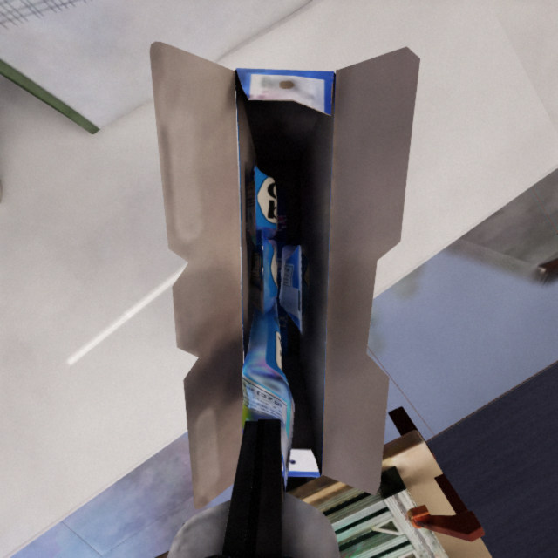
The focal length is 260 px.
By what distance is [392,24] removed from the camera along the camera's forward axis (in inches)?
8.81

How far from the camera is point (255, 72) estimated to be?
10.4cm

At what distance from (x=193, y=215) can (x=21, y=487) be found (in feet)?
1.446

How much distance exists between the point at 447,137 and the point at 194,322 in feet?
0.899

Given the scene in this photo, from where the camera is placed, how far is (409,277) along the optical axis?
3.749ft

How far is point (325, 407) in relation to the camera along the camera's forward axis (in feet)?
0.447

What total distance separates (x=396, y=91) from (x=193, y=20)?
0.165 metres

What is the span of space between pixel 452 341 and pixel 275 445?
139.8cm

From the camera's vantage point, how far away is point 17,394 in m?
0.290

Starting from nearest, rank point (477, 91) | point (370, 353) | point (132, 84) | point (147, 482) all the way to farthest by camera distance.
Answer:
point (132, 84)
point (477, 91)
point (370, 353)
point (147, 482)

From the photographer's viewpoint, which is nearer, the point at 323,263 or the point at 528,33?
the point at 323,263

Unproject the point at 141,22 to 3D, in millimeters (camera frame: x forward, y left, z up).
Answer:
(163, 85, 159)

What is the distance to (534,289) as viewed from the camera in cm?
115.3

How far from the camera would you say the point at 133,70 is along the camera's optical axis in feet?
0.648

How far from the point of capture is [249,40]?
8.88 inches

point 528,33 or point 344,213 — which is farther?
point 528,33

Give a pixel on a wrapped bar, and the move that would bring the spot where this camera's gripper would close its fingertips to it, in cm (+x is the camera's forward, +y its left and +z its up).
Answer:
(259,292), offset (6.3, 0.6, 4.9)

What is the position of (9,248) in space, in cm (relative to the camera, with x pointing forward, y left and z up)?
(25.9, 26.7, 3.1)
